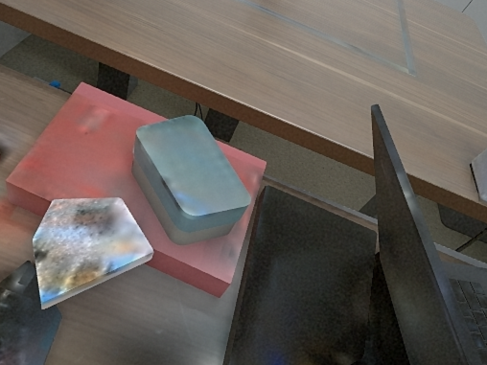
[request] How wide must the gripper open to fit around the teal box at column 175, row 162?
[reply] Roughly 8.5 centimetres
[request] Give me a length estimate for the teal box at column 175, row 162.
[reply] Roughly 12.4 centimetres
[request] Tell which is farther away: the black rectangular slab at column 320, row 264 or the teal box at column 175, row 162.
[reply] The black rectangular slab
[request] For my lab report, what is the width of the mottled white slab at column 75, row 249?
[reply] Roughly 8.4 centimetres
